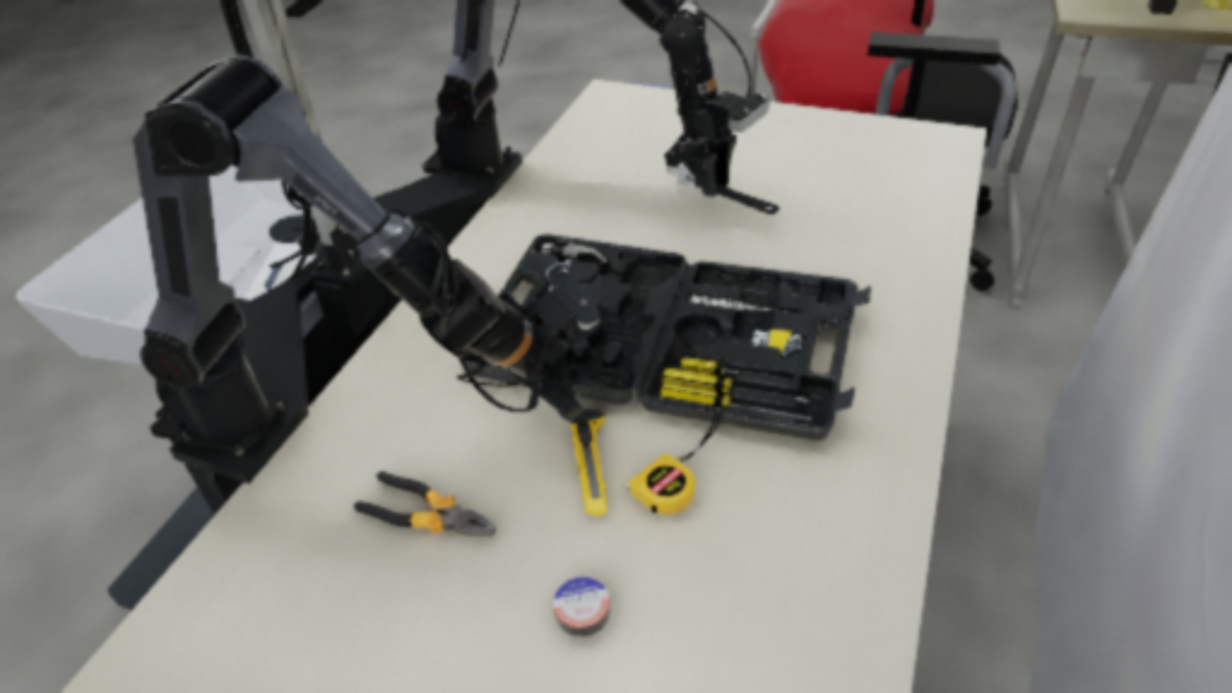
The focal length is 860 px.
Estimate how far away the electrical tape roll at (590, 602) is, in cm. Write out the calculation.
Physical span ~ 5.4 cm
Opposite edges: (582, 577), (582, 637)
Span in the image = 637 - 577 = 60 px
Depth = focal length * physical span / span in the image = 860 * 5.4 / 60 = 77.4 cm
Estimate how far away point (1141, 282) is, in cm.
139.4
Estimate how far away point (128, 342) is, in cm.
113.7
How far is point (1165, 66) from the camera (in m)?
1.78
